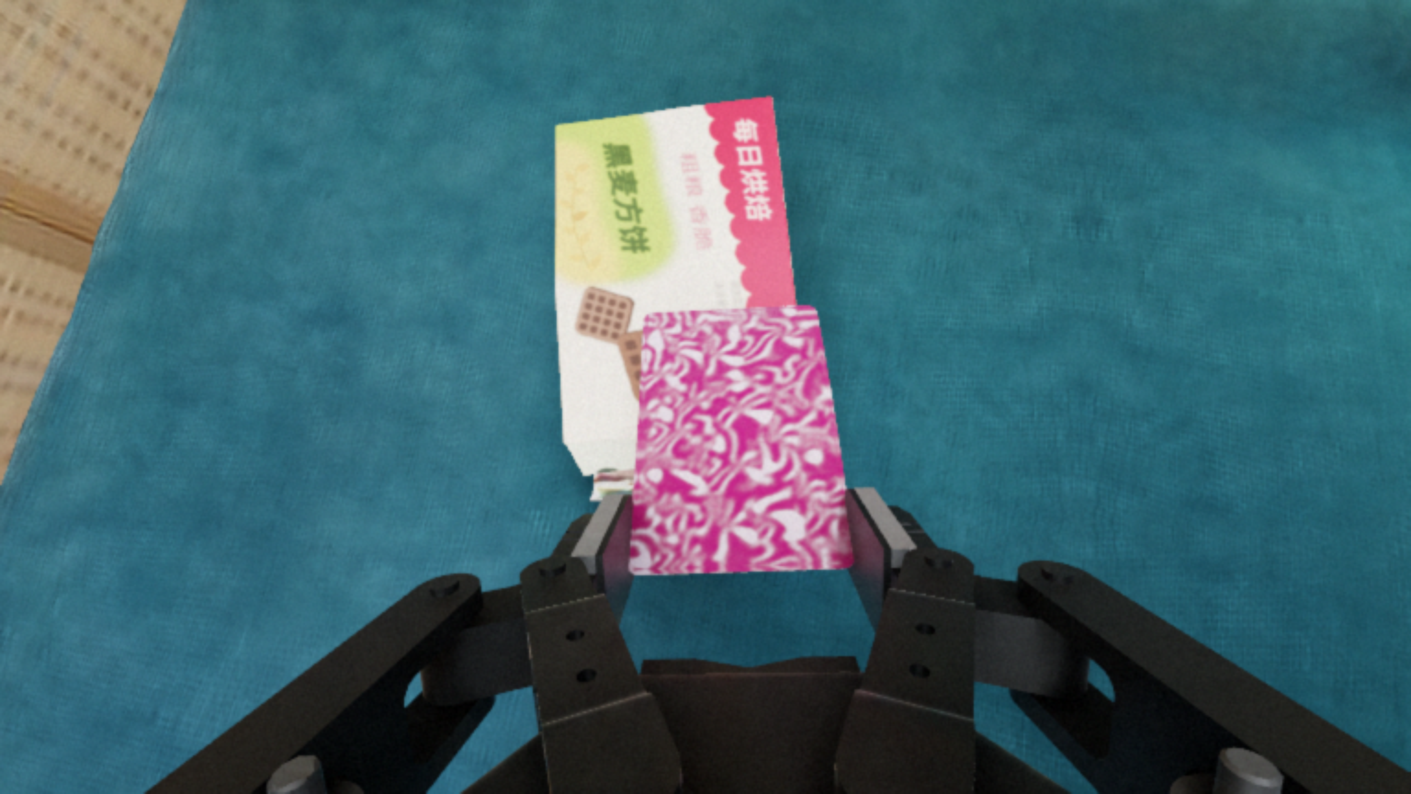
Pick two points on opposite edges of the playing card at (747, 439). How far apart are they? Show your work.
Physical size ≈ 5.7 cm
Endpoints: (635, 443), (837, 436)
Size in pixels = √((837 − 635)² + (443 − 436)²) = 202 px
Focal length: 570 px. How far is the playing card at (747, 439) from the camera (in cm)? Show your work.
Depth = focal length × physical size ÷ size in pixels = 570 × 5.7 ÷ 202 = 16.1 cm
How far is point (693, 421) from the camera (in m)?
0.165
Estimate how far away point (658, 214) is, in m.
0.247
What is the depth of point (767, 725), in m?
0.069
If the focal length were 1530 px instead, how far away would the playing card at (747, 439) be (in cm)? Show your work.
Depth = focal length × physical size ÷ size in pixels = 1530 × 5.7 ÷ 202 = 43.2 cm
